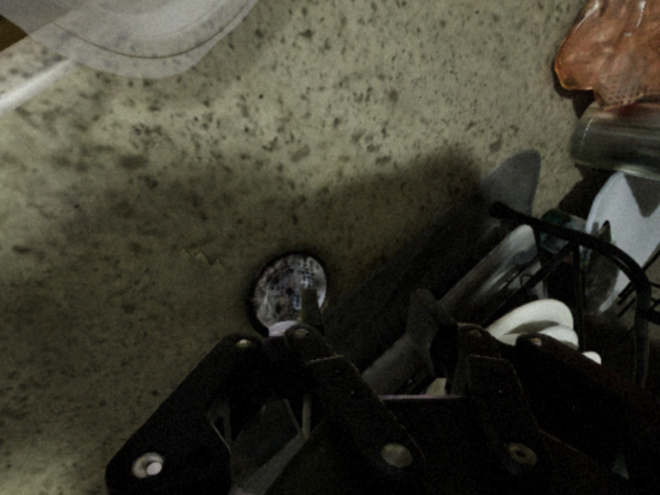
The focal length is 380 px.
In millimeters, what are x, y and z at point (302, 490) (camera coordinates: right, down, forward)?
(-5, 47, 67)

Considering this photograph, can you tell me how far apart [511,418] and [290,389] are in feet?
0.213

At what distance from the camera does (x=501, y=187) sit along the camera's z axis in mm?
395

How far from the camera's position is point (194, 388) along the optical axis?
90 mm

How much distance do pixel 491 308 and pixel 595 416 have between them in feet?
1.021

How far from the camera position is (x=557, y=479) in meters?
0.074

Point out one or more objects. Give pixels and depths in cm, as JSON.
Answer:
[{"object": "black rack", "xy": [487, 284], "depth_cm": 38.2}]

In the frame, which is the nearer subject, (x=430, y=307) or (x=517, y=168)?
(x=430, y=307)

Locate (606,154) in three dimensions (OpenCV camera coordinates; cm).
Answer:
(27.4, -8.9, 40.0)

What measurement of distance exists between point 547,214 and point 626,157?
0.090m

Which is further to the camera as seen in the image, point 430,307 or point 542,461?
point 430,307

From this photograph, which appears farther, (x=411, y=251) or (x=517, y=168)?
(x=517, y=168)

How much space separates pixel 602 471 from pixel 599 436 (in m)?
0.039

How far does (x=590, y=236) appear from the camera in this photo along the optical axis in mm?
328

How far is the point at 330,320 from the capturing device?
13.40 inches

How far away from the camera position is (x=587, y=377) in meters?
0.105

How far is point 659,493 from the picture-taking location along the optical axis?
3.11 inches

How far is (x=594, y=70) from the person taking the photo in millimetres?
358
